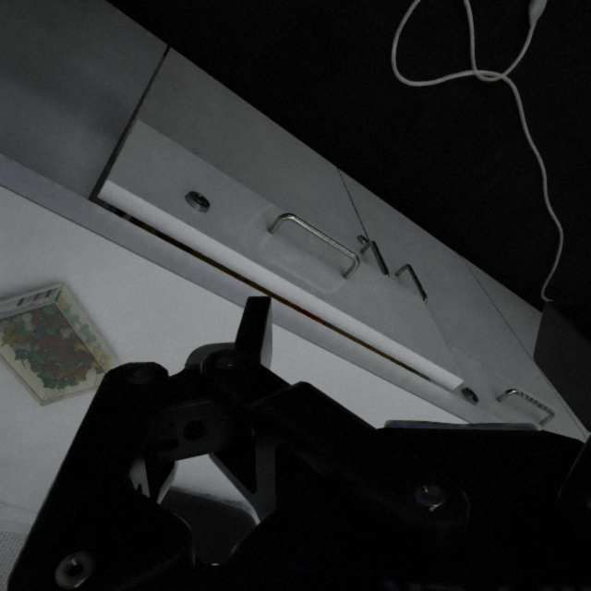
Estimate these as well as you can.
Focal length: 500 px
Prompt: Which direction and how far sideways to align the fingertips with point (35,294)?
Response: 0.232 m to the left

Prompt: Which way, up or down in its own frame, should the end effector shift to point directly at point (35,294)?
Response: Down

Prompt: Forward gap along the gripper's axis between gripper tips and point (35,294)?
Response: 0.180 m

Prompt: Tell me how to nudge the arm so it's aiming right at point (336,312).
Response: 0.002 m to the left / 0.141 m down

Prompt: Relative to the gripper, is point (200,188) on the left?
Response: Yes

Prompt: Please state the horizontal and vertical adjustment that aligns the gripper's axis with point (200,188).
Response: 0.135 m to the left / 0.031 m down

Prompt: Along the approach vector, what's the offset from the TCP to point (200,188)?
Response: 0.329 m

